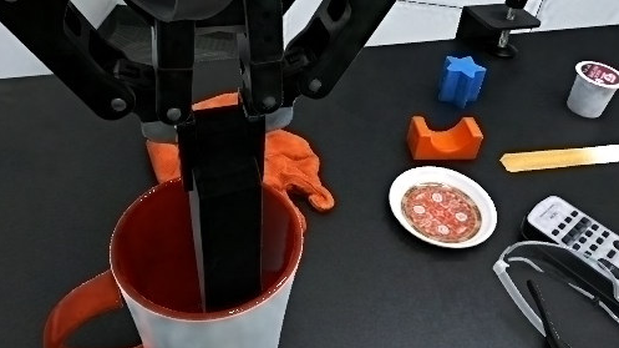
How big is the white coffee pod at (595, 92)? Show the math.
Real span ≈ 6.0 cm
Edges: (589, 118), (602, 64)
Span in the image = sqrt((602 - 589)^2 + (118 - 64)^2) = 56 px
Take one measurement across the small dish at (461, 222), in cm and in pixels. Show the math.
Real span ≈ 8.5 cm
Edges: (393, 183), (491, 232)
Span in the image = sqrt((491 - 393)^2 + (232 - 183)^2) = 110 px
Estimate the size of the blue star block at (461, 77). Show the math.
Real span ≈ 5.3 cm
Edges: (453, 102), (468, 56)
Span in the image = sqrt((468 - 453)^2 + (102 - 56)^2) = 48 px
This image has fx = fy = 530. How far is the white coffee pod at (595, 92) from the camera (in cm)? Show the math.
Depth = focal length * real span / span in the image = 530 * 6.0 / 56 = 56.8 cm
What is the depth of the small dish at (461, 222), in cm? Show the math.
Depth = focal length * real span / span in the image = 530 * 8.5 / 110 = 41.0 cm
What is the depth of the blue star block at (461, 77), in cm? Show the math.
Depth = focal length * real span / span in the image = 530 * 5.3 / 48 = 58.5 cm
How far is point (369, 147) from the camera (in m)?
0.49
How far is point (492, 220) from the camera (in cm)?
41.6
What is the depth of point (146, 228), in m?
0.28
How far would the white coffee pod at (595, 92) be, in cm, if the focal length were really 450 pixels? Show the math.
Depth = focal length * real span / span in the image = 450 * 6.0 / 56 = 48.2 cm
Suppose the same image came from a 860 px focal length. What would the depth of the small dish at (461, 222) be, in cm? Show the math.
Depth = focal length * real span / span in the image = 860 * 8.5 / 110 = 66.5 cm
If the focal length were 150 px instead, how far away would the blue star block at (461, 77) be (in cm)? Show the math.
Depth = focal length * real span / span in the image = 150 * 5.3 / 48 = 16.6 cm
